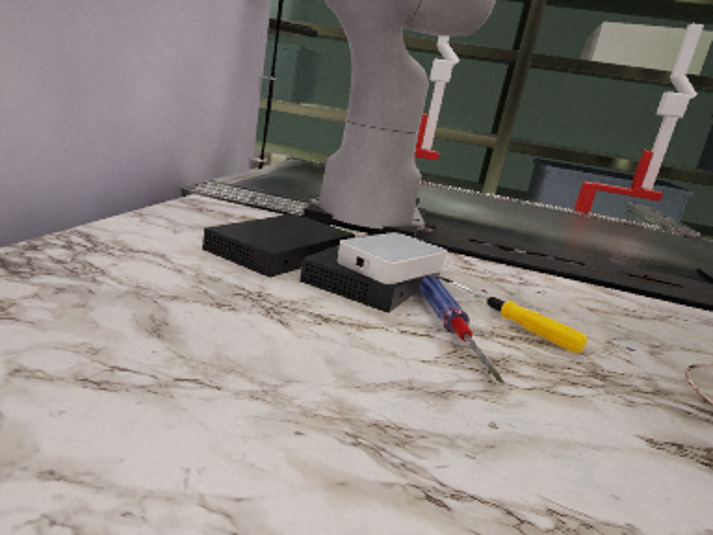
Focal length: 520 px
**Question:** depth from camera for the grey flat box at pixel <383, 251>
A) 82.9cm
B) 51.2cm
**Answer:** B)

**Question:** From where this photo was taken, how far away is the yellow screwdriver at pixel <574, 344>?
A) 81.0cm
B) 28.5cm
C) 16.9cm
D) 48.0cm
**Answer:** D)

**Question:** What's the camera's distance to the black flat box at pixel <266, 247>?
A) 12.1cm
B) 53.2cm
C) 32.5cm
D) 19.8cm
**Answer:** B)

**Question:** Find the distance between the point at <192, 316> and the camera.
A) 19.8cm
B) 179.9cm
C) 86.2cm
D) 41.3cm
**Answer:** D)

